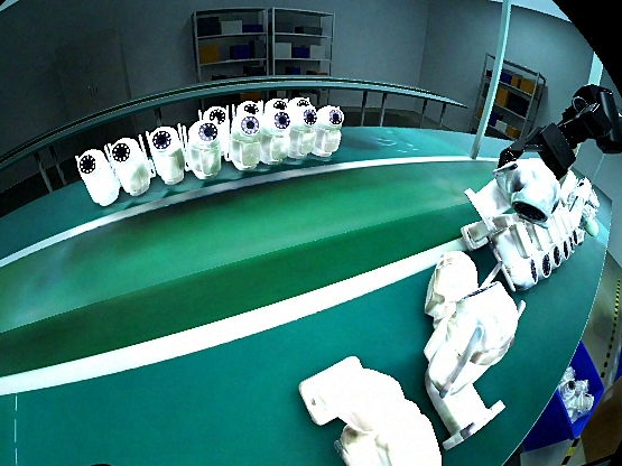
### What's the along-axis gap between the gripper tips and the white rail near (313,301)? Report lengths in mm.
The white rail near (313,301): 339 mm.

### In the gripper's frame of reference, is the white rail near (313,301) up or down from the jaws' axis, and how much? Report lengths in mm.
The gripper should go 55 mm down.

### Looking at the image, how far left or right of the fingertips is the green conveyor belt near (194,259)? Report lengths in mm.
It comes to 156 mm to the left.

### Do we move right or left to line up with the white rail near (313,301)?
From what I can see, right.

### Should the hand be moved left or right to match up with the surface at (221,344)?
Left, as far as I can tell.

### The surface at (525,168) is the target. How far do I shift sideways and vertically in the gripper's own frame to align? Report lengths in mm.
The alignment correction needed for the surface at (525,168) in the end effector's frame is 314 mm to the right and 160 mm up.

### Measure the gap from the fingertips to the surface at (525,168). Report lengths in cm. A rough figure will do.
Roughly 39 cm.

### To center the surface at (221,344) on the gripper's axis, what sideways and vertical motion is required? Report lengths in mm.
Move the gripper 77 mm to the left and 101 mm down.

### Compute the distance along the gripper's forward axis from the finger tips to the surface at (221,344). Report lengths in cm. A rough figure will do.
Around 28 cm to go.

